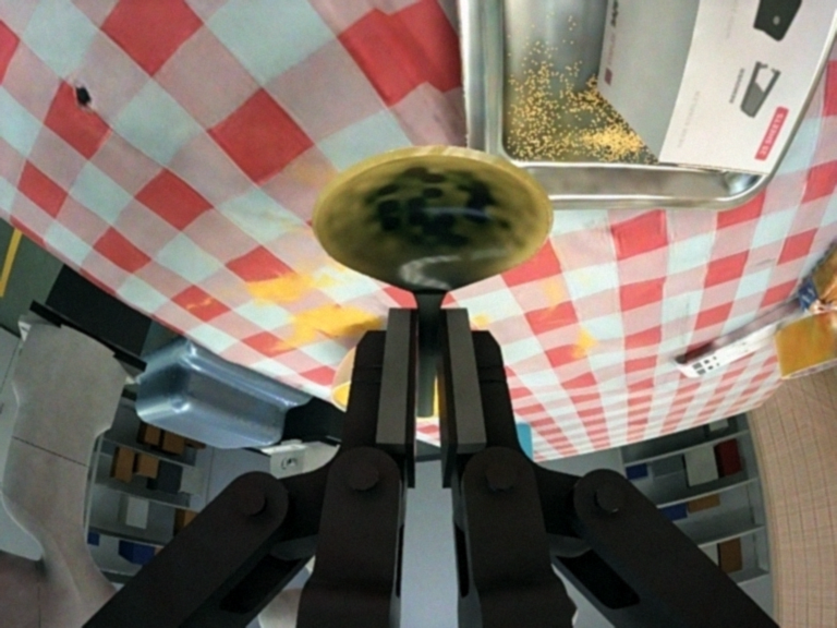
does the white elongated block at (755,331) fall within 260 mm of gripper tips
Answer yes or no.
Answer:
No.
